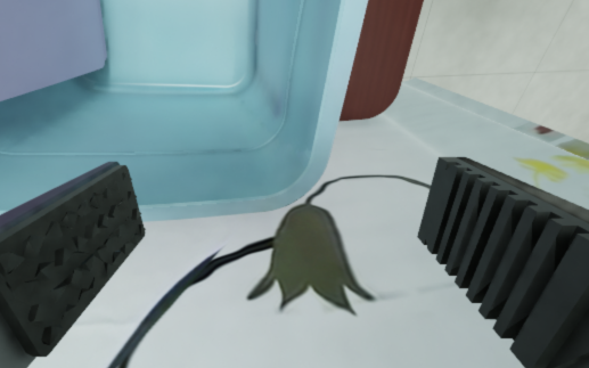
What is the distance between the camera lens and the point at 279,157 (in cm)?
20.9

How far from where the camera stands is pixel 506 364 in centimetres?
14.1

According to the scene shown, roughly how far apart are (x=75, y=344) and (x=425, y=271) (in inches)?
8.74

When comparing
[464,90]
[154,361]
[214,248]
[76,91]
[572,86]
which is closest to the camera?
[154,361]

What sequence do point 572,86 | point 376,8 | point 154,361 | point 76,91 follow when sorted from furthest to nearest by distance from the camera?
point 572,86 > point 376,8 > point 76,91 > point 154,361

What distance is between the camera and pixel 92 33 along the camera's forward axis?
0.852 ft

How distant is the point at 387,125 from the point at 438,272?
0.928ft

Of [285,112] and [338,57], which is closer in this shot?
[338,57]

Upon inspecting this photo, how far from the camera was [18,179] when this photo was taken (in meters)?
0.17

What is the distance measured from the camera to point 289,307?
159 mm

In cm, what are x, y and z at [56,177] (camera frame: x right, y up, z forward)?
(-17.5, 0.5, 17.5)

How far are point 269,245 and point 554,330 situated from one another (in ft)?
0.57

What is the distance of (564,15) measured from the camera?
121.5 centimetres

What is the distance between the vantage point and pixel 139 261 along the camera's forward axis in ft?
0.61

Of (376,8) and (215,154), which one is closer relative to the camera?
(215,154)

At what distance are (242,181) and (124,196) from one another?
0.427 feet

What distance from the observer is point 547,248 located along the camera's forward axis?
4.3cm

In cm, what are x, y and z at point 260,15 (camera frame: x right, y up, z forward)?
(-4.0, 18.2, 29.2)

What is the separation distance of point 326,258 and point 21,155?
25.3 cm

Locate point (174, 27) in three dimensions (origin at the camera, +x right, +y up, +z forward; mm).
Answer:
(-141, 180, 300)

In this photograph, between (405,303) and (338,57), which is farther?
(405,303)

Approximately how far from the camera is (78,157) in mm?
197

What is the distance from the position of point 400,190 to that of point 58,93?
37.7cm
